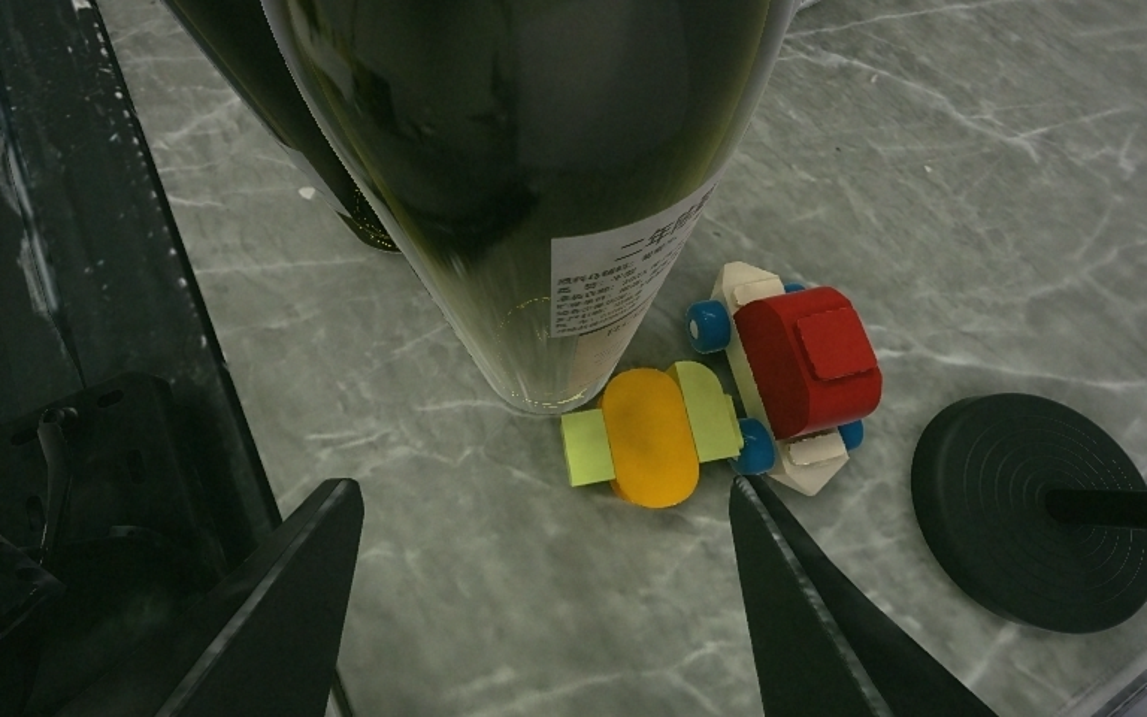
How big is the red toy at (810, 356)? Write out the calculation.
True size: about 6.0 cm
Opposite edges: (788, 293), (835, 427)
Apparent size = sqrt((835 - 788)^2 + (427 - 293)^2) = 142 px
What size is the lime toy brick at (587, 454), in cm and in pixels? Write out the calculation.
True size: about 3.2 cm
Opposite edges: (579, 412), (593, 482)
Apparent size = sqrt((593 - 579)^2 + (482 - 412)^2) = 71 px
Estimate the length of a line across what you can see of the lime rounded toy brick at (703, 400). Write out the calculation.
True size: about 4.7 cm
Opposite edges: (689, 361), (725, 458)
Apparent size = sqrt((725 - 689)^2 + (458 - 361)^2) = 103 px
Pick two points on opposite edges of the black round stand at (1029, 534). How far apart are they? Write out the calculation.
True size: about 11.2 cm
Opposite edges: (1029, 394), (1029, 627)
Apparent size = 627 - 394 = 233 px
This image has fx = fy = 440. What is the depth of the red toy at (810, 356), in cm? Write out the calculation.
Distance from the camera = focal length * true size / apparent size = 440 * 6.0 / 142 = 18.6 cm
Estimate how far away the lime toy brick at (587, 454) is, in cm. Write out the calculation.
Distance from the camera = focal length * true size / apparent size = 440 * 3.2 / 71 = 19.8 cm
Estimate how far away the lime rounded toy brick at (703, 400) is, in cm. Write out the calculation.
Distance from the camera = focal length * true size / apparent size = 440 * 4.7 / 103 = 20.1 cm
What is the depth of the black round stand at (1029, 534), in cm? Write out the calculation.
Distance from the camera = focal length * true size / apparent size = 440 * 11.2 / 233 = 21.2 cm
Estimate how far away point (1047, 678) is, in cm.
21.1
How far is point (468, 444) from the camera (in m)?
0.228
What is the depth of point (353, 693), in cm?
19.6
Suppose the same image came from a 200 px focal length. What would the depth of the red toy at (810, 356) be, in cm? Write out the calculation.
Distance from the camera = focal length * true size / apparent size = 200 * 6.0 / 142 = 8.5 cm
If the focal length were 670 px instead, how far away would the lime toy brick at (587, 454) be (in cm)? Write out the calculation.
Distance from the camera = focal length * true size / apparent size = 670 * 3.2 / 71 = 30.2 cm
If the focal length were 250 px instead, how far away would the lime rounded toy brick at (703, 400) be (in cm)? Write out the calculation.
Distance from the camera = focal length * true size / apparent size = 250 * 4.7 / 103 = 11.4 cm
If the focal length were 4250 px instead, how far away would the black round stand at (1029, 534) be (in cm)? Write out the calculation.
Distance from the camera = focal length * true size / apparent size = 4250 * 11.2 / 233 = 204.3 cm
